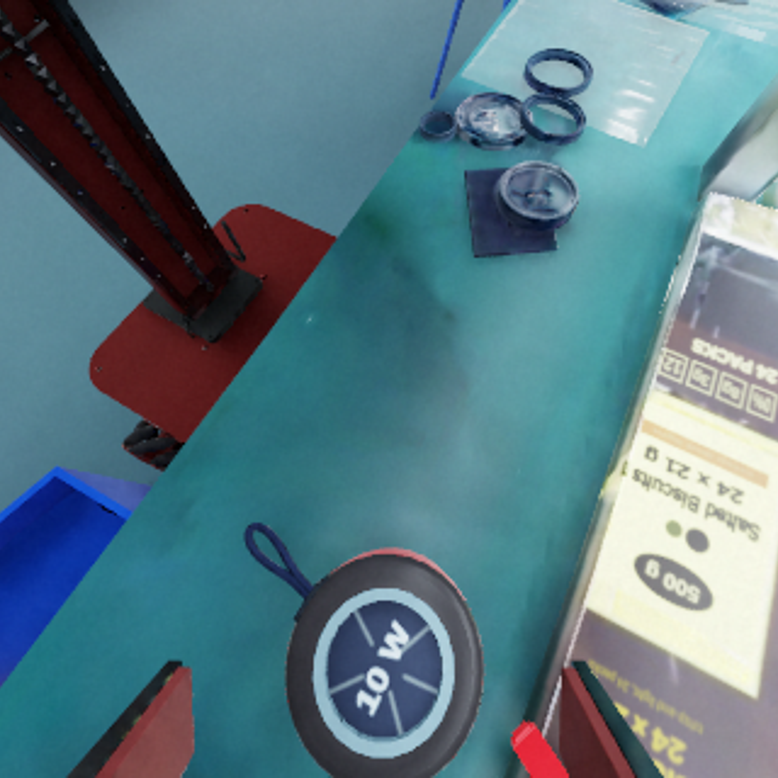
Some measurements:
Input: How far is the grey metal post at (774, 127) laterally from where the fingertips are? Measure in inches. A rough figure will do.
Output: Roughly 11 in to the right for the grey metal post at (774, 127).
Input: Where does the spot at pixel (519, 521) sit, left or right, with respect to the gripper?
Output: Right.
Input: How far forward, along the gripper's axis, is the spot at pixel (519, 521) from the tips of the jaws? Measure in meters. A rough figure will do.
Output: 0.14 m in the pointing direction.
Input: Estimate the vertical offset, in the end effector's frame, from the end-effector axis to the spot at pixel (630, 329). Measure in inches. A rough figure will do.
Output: In the tool frame, the vertical correction needed to align with the spot at pixel (630, 329) is 4 in up.
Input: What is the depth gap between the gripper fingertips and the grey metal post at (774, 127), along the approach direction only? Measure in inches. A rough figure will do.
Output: Around 8 in to go.
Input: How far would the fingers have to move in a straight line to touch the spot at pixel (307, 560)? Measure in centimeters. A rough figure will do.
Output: Estimated at 15 cm.
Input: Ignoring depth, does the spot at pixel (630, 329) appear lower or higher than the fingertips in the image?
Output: In the image, the spot at pixel (630, 329) appears higher than the fingertips.
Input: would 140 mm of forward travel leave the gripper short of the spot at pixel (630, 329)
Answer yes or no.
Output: yes
